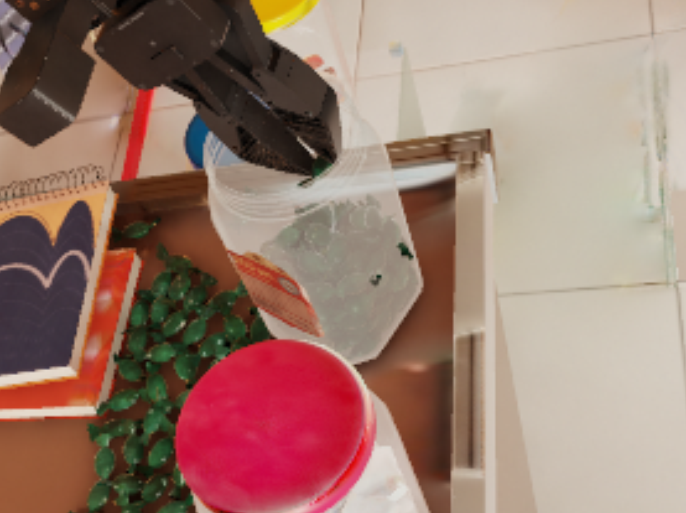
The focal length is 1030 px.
The spiral notebook at column 6, row 311 lies at roughly 87.9 cm from the camera.
The distance between the lens and the red ledger at column 127, row 261 is 91.0 cm.
The nearer to the camera, of the surface at column 21, row 65 and the surface at column 78, row 415, is the surface at column 21, row 65.
In this photo, of the surface at column 385, row 397 and the red jar lid at column 241, row 464, the one closer to the camera is the red jar lid at column 241, row 464.
